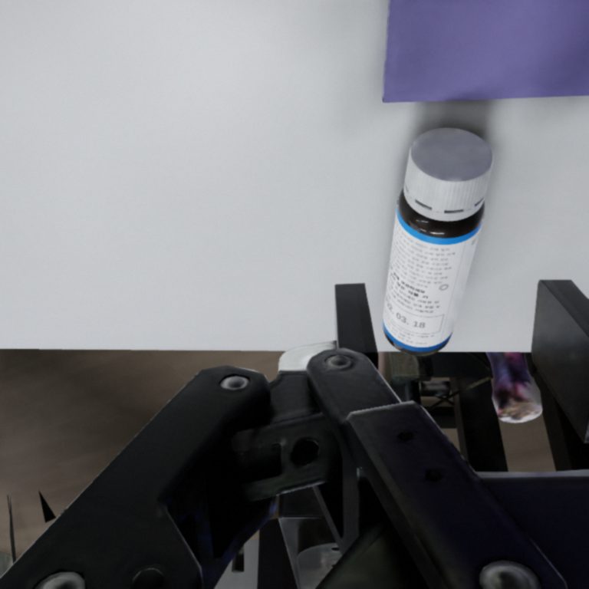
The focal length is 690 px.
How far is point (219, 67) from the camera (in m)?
0.17
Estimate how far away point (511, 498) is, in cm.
9.2
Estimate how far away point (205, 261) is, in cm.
22.8
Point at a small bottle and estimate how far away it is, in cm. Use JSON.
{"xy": [431, 303], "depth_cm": 20.5}
